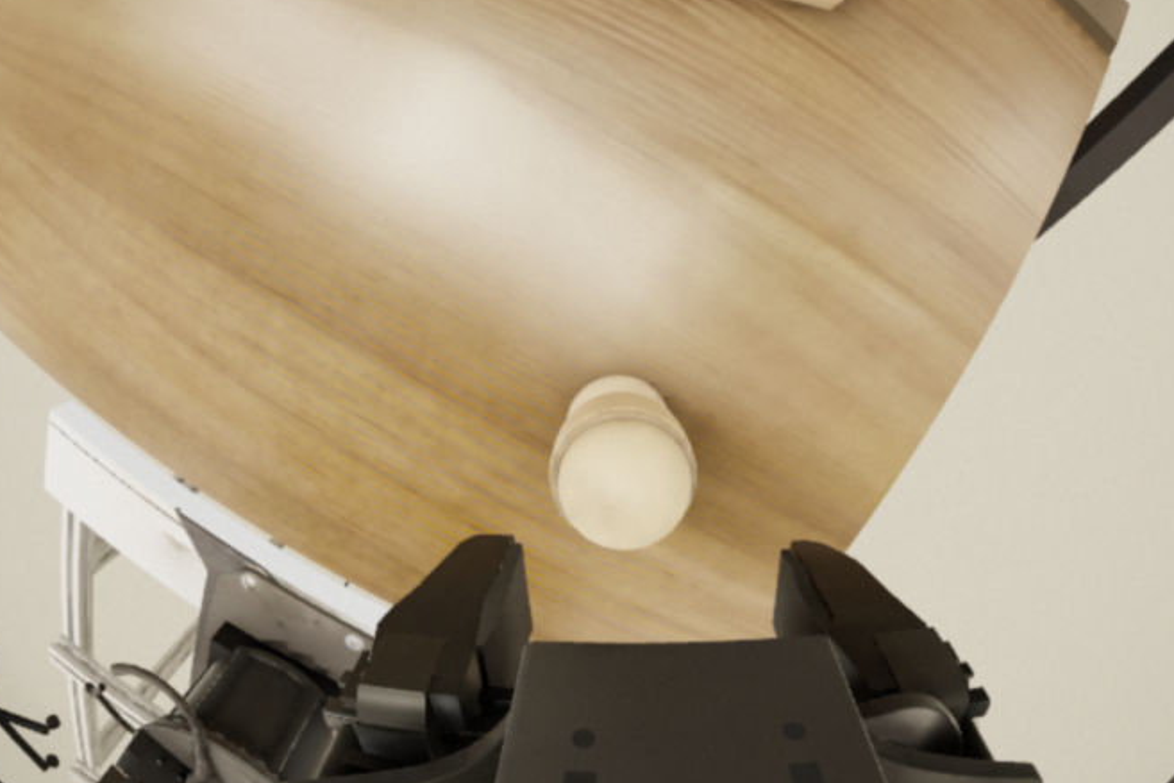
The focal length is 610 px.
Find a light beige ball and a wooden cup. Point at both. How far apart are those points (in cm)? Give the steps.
Light beige ball: at (638, 481), depth: about 16.8 cm
Wooden cup: at (633, 404), depth: about 18.9 cm
Difference in the image plane: about 2.1 cm
Depth difference = 18.9 - 16.8 = 2.1 cm
Distance = sqrt(difference in the image plane^2 + depth difference^2) = sqrt(2.1^2 + 2.1^2) = 3.0 cm
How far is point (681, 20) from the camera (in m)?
0.204
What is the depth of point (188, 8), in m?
0.186
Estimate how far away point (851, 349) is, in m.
0.240
